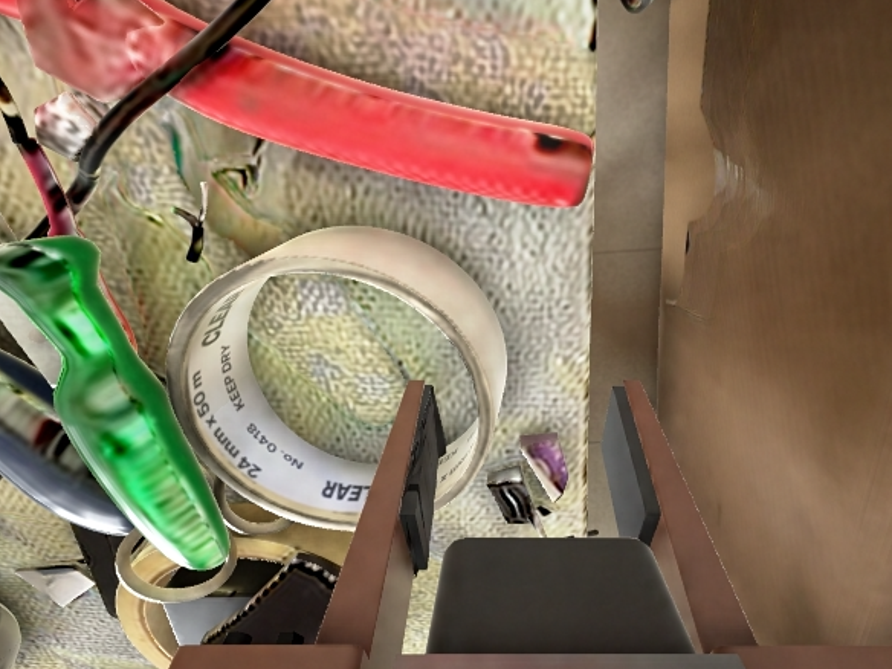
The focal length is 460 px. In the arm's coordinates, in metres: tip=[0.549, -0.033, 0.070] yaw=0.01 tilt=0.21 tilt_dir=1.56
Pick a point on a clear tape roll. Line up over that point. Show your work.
Clear tape roll: at (229, 410)
Going straight down, the gripper lands at: (520, 368)
Error right in the image ≈ -0.090 m
Error up in the image ≈ -0.007 m
Image right, in the arm's axes = (cos(yaw), sin(yaw)) = (cos(0.01), sin(0.01)) = (1.000, 0.010)
Image up, in the arm's axes = (-sin(yaw), cos(yaw)) = (-0.010, 1.000)
Move = error right * image right + error up * image up = -0.090 * (1.000, 0.010) + (-0.007) * (-0.010, 1.000) = (-0.090, -0.008) m
Target = tip + move = (0.549, -0.033) + (-0.090, -0.008) = (0.459, -0.041) m
Length of the move = sqrt((-0.090)^2 + (-0.008)^2) = 0.090 m
Lined up before the move (within 0.02 m)? 0.090 >= 0.02, so no
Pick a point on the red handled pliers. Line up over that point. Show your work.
Red handled pliers: at (324, 118)
Going straight down, the gripper lands at: (520, 368)
Error right in the image ≈ -0.043 m
Error up in the image ≈ 0.076 m
Image right, in the arm's axes = (cos(yaw), sin(yaw)) = (cos(0.01), sin(0.01)) = (1.000, 0.010)
Image up, in the arm's axes = (-sin(yaw), cos(yaw)) = (-0.010, 1.000)
Move = error right * image right + error up * image up = -0.043 * (1.000, 0.010) + 0.076 * (-0.010, 1.000) = (-0.044, 0.076) m
Target = tip + move = (0.549, -0.033) + (-0.044, 0.076) = (0.505, 0.043) m
Length of the move = sqrt((-0.044)^2 + 0.076^2) = 0.088 m
Lined up before the move (within 0.02 m)? 0.088 >= 0.02, so no
